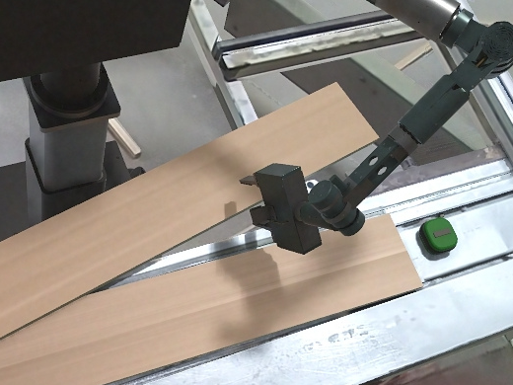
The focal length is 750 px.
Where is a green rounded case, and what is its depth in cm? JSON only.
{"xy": [441, 235], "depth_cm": 153.6}
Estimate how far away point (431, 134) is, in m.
1.132
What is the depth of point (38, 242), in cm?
136.7
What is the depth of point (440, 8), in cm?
114.5
